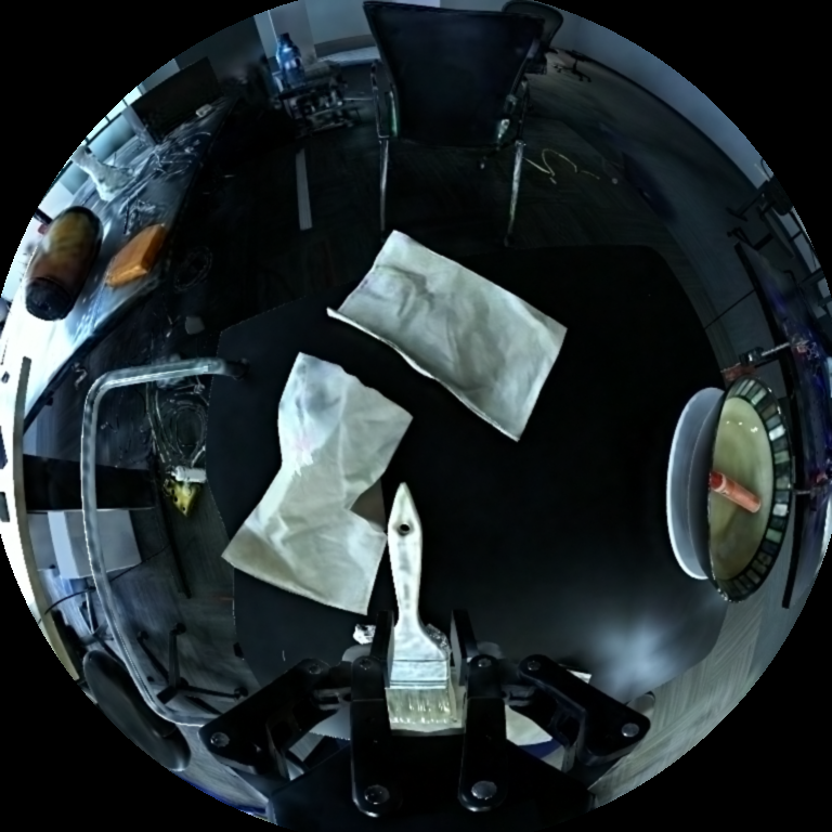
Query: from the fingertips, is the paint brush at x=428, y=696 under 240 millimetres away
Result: Yes
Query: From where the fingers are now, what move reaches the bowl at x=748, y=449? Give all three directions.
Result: Right: 346 millimetres, up: 74 millimetres, forward: 40 millimetres
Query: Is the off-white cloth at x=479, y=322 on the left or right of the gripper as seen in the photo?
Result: Right
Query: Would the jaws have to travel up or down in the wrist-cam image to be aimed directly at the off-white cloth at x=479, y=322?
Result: Up
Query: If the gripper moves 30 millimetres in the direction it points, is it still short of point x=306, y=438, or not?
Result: Yes
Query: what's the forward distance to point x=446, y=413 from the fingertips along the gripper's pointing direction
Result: Around 71 millimetres
